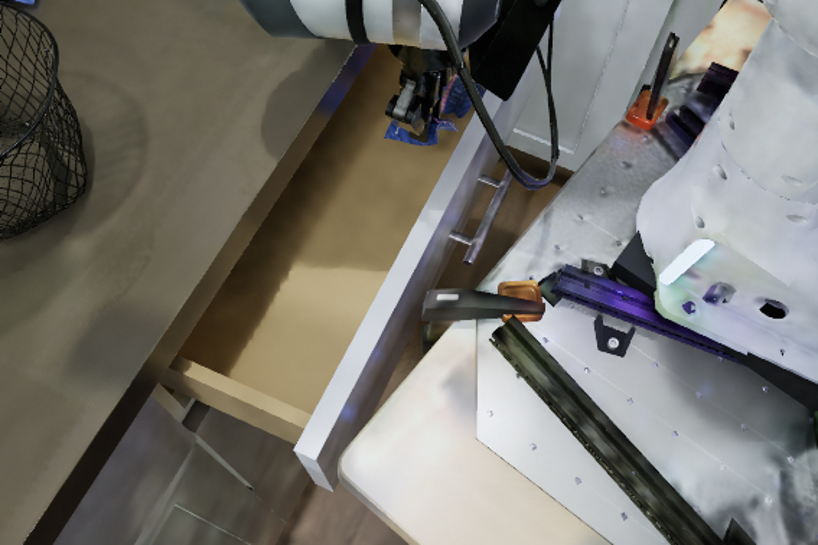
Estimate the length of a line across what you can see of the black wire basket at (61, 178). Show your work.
Actual size: about 14.7 cm
Opposite edges: (44, 24), (44, 222)
Apparent size = 222 - 24 = 198 px
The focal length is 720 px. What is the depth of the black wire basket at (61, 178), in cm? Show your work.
Distance from the camera = focal length * actual size / apparent size = 720 * 14.7 / 198 = 53.5 cm
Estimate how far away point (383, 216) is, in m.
0.785
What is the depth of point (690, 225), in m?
0.524
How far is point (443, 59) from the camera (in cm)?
63.1
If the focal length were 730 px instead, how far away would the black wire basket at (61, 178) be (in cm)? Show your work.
Distance from the camera = focal length * actual size / apparent size = 730 * 14.7 / 198 = 54.2 cm
